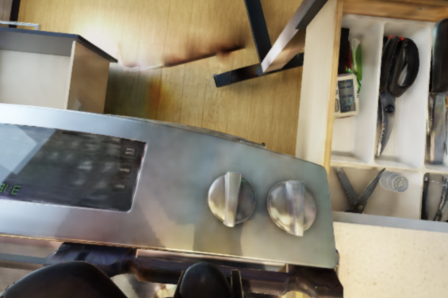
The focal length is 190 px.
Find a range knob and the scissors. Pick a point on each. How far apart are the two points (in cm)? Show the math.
Range knob: at (222, 200), depth: about 20.6 cm
Scissors: at (393, 62), depth: about 37.1 cm
Gap across the image: about 38.9 cm
Depth gap = 37.1 - 20.6 = 16.5 cm
Straight-line distance = sqrt(gap across the image^2 + depth gap^2) = sqrt(38.9^2 + 16.5^2) = 42.3 cm
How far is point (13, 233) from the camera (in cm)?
20.0
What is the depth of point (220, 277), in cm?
13.3
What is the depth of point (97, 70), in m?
0.944
